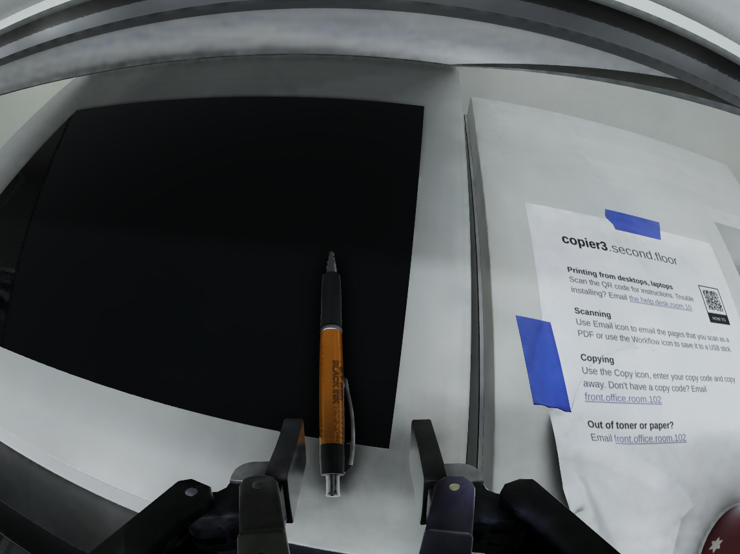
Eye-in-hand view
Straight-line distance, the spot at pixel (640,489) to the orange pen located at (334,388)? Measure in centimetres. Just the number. 18.3
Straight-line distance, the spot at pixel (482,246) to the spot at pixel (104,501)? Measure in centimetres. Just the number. 31.3
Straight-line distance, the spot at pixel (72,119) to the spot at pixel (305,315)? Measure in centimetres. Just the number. 42.7
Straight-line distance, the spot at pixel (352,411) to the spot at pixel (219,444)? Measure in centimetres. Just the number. 6.9
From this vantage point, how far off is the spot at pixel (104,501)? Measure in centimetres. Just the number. 17.1
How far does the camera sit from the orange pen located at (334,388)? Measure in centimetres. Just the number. 18.5
